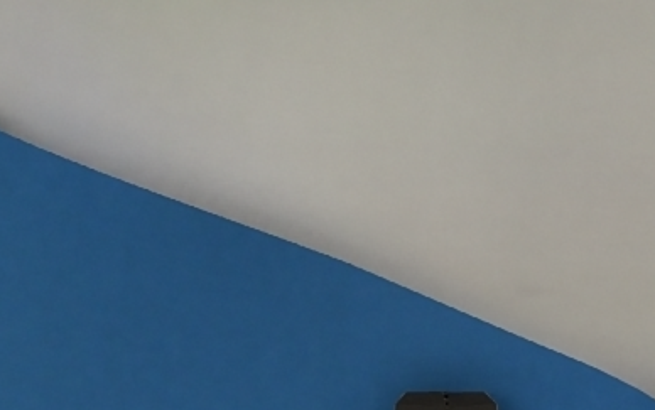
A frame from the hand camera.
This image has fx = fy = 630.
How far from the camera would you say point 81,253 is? Depth: 4.3 in.
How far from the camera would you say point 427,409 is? Depth: 3.9 in.
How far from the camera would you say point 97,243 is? Depth: 4.3 in.
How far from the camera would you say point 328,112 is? Depth: 4.8 in.
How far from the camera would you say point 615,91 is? Depth: 4.4 in.
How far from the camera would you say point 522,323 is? Depth: 4.4 in.
